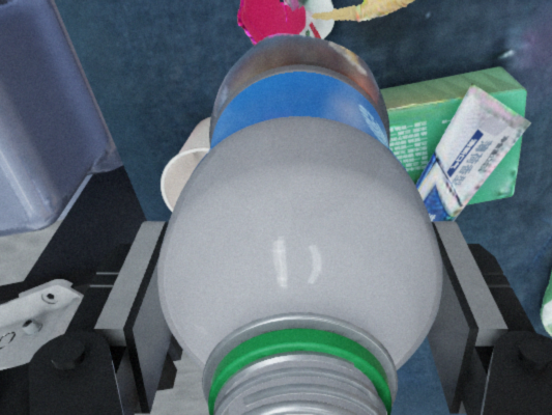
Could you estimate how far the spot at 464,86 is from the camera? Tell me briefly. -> From the viewpoint of this photo, the spot at 464,86 is 41.1 cm away.
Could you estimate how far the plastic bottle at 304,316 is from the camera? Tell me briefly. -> From the viewpoint of this photo, the plastic bottle at 304,316 is 8.1 cm away.
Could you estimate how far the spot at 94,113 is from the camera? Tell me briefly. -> From the viewpoint of this photo, the spot at 94,113 is 63.3 cm away.
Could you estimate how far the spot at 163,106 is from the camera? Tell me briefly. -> From the viewpoint of this photo, the spot at 163,106 is 46.4 cm away.
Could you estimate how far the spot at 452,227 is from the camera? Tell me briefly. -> From the viewpoint of this photo, the spot at 452,227 is 11.7 cm away.
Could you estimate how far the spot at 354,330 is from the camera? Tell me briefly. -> From the viewpoint of this photo, the spot at 354,330 is 8.2 cm away.
